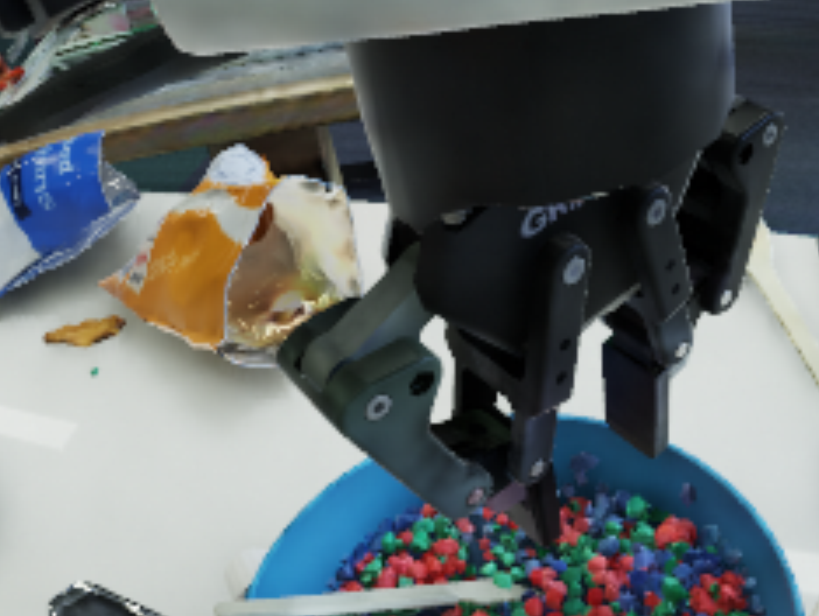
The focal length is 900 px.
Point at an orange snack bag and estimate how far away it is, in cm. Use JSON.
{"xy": [264, 246], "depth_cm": 52.6}
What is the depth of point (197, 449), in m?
0.42
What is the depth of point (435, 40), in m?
0.13
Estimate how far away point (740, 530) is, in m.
0.28
